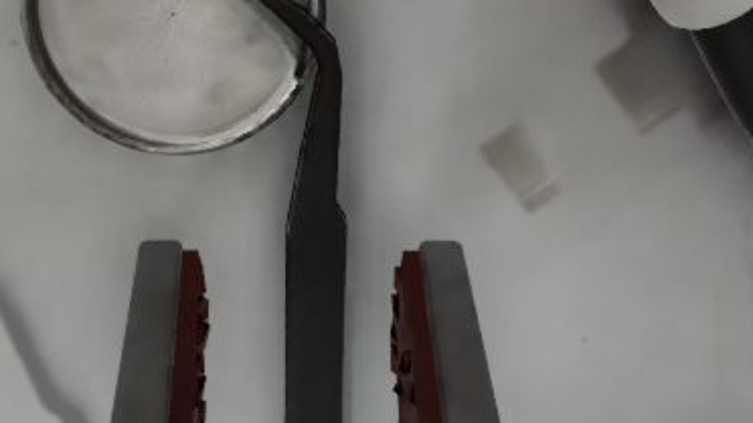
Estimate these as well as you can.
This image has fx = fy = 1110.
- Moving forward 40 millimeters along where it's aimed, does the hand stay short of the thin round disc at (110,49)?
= no
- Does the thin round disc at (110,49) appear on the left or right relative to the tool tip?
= left
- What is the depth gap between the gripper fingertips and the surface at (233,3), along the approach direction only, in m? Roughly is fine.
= 0.03
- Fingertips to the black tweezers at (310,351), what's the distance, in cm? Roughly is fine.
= 2
